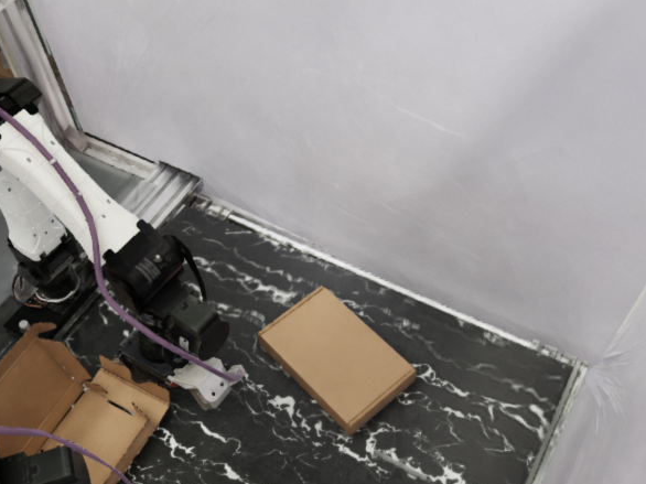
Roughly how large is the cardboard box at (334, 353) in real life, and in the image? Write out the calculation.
Real size ≈ 21.1 cm
Edge pixels: (290, 308), (385, 405)
Size in the image = √((385 - 290)² + (405 - 308)²) = 136 px
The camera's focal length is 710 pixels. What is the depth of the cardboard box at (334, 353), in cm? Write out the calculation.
Distance from the camera = focal length · real size / size in the image = 710 · 21.1 / 136 = 110.2 cm
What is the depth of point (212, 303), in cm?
114.4
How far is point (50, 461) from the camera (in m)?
0.75
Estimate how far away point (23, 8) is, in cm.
114.1
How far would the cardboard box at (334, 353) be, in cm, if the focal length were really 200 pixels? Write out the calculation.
Distance from the camera = focal length · real size / size in the image = 200 · 21.1 / 136 = 31.0 cm
